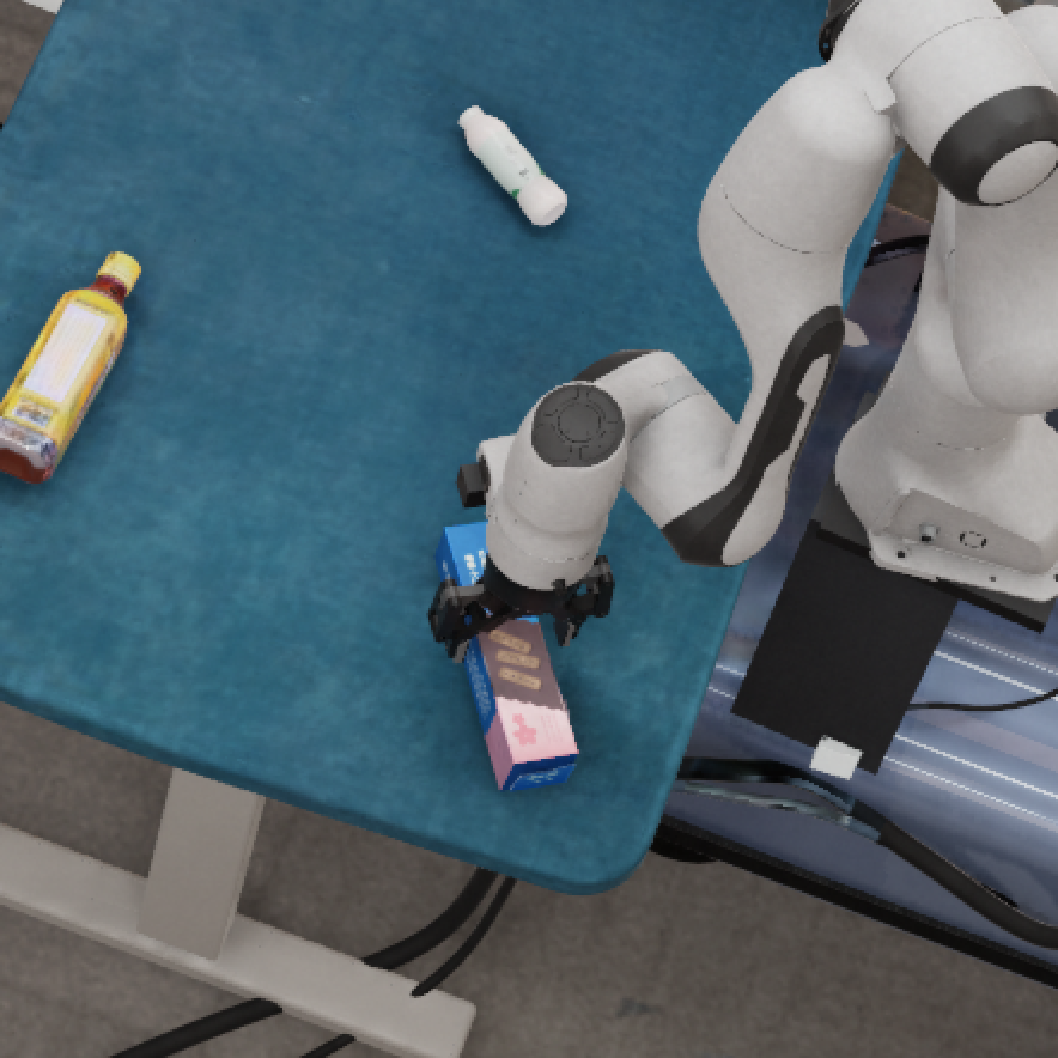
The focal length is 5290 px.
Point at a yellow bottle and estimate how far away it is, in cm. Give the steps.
Position in the image: (84, 321)
Edge pixels: (26, 356), (95, 395)
Span in pixels = sqrt((95 - 26)**2 + (395 - 356)**2) = 79 px
Actual span ~ 6.5 cm
Depth = focal length * actual span / span in pixels = 5290 * 6.5 / 79 = 435.3 cm
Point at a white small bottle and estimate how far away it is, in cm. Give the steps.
Position in the image: (503, 166)
Edge pixels: (471, 118), (557, 218)
Span in pixels = sqrt((557 - 471)**2 + (218 - 118)**2) = 132 px
Actual span ~ 11.3 cm
Depth = focal length * actual span / span in pixels = 5290 * 11.3 / 132 = 452.9 cm
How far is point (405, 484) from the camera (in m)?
4.324
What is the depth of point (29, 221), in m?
4.391
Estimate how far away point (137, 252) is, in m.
4.394
